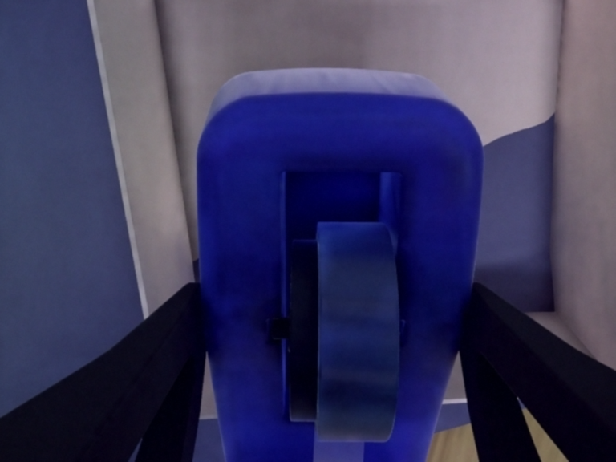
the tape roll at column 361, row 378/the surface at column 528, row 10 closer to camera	The tape roll at column 361, row 378
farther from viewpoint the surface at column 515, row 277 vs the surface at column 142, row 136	The surface at column 515, row 277
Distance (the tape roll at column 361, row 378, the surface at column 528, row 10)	17 centimeters
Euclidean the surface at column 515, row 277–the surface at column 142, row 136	16 centimeters
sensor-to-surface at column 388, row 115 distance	10 centimeters
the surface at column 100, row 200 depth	23 centimeters
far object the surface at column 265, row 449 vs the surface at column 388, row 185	The surface at column 265, row 449
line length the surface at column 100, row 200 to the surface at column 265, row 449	13 centimeters
